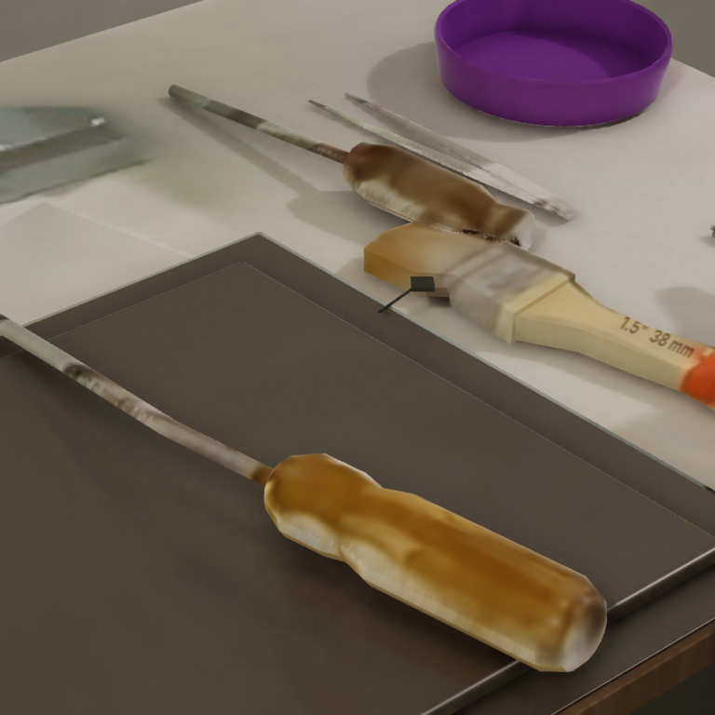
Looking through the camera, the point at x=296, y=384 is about 0.81 m away.
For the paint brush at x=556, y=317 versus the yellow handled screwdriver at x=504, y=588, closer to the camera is the yellow handled screwdriver.
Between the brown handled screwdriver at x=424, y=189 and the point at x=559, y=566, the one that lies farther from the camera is the brown handled screwdriver at x=424, y=189.
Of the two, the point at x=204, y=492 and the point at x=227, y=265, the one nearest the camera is the point at x=204, y=492.
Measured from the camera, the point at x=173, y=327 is 0.84 m away.
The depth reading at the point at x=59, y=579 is 0.72 m.
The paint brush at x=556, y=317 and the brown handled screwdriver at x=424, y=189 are 0.09 m apart.
